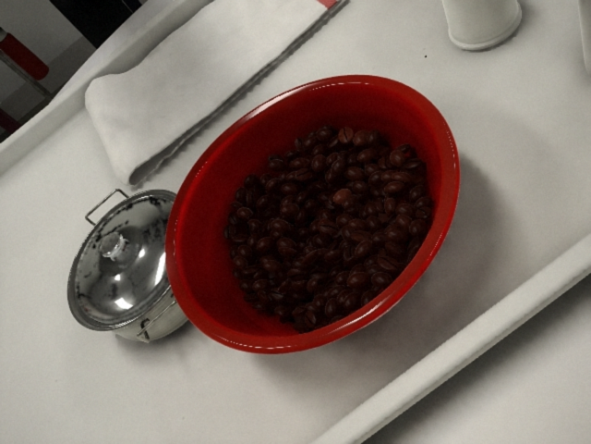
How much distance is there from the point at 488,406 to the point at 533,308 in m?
0.050

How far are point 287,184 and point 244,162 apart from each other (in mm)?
33

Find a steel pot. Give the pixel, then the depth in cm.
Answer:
(145, 331), 33.4 cm

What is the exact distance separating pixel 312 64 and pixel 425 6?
9.1 centimetres

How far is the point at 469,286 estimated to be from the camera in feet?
0.946

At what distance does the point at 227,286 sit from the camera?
327 millimetres

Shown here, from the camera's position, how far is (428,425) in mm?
265

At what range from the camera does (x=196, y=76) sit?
48.8cm

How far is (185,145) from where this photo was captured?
18.13 inches

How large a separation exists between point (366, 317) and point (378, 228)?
7.1 centimetres

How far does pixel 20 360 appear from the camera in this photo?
41.9 centimetres

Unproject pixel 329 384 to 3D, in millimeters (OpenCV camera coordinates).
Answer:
(17, 84, 297)

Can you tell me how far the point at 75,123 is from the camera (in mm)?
564

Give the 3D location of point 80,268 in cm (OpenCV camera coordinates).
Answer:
(-13.8, 3.0, 37.1)

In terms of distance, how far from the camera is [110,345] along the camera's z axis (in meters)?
0.384

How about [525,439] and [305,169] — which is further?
[305,169]

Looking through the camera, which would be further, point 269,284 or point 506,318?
point 269,284
